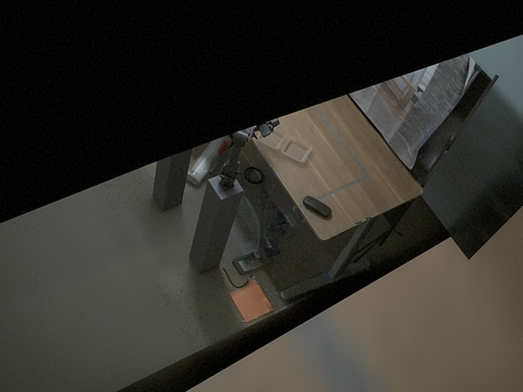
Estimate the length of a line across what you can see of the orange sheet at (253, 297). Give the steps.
Actual size ≈ 19.2 cm
Opposite edges: (236, 306), (263, 293)
Apparent size = √((263 − 236)² + (306 − 293)²) = 30 px
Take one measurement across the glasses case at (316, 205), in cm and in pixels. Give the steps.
Actual size ≈ 16.3 cm
Opposite edges: (304, 198), (330, 214)
Apparent size = √((330 − 304)² + (214 − 198)²) = 31 px
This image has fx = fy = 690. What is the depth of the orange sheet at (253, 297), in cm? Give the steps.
Depth = focal length × actual size ÷ apparent size = 690 × 19.2 ÷ 30 = 441.6 cm
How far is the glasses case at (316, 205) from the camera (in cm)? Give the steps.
Depth = focal length × actual size ÷ apparent size = 690 × 16.3 ÷ 31 = 362.8 cm
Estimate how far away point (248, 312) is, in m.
4.201
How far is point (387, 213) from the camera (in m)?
4.302
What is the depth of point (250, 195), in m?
4.676
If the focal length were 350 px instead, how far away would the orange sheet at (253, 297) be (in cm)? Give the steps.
Depth = focal length × actual size ÷ apparent size = 350 × 19.2 ÷ 30 = 224.0 cm
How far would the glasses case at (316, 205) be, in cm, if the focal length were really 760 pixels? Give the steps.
Depth = focal length × actual size ÷ apparent size = 760 × 16.3 ÷ 31 = 399.6 cm
